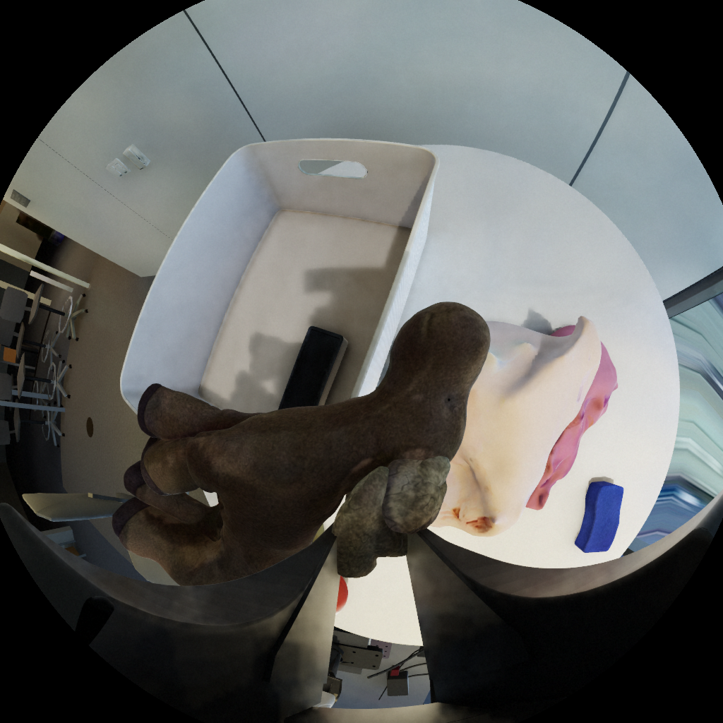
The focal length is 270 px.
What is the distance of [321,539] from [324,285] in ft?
1.167

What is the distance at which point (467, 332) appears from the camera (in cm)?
9.2

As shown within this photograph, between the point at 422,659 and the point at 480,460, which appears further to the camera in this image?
the point at 422,659

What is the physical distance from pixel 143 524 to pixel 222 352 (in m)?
0.332

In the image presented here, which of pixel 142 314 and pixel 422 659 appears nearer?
pixel 142 314

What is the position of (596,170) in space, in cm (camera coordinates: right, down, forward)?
(71.1, -57.9, 45.0)

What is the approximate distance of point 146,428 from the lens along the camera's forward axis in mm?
113

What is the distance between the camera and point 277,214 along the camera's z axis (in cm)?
42.6

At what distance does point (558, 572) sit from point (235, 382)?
1.385 ft

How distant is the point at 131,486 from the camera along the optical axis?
0.106m

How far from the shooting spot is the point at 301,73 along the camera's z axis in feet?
1.291

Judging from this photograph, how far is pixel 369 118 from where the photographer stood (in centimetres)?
54.6

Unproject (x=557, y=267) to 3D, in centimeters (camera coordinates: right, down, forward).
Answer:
(30.8, -14.7, 33.2)

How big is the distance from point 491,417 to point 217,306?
0.404 m

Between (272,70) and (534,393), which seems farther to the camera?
(272,70)

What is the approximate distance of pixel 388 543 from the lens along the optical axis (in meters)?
0.084

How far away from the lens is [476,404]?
0.779 feet
